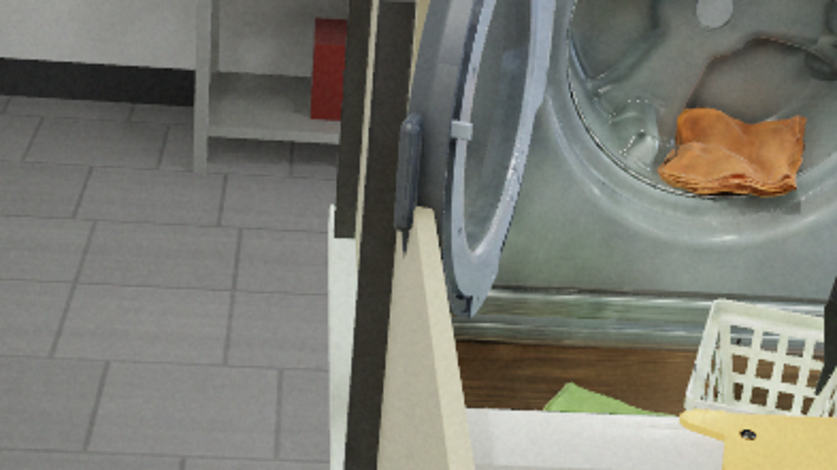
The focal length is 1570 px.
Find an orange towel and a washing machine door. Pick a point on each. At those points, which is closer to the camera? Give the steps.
Orange towel: pixel (706, 154), depth ≈ 112.2 cm
Washing machine door: pixel (473, 137), depth ≈ 85.0 cm
Depths: 85.0 < 112.2
Closer to the camera: washing machine door
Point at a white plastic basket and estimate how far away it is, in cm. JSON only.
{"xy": [801, 326], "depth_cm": 102.6}
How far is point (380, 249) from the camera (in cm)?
90.4
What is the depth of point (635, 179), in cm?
109.3
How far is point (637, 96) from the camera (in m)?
1.145
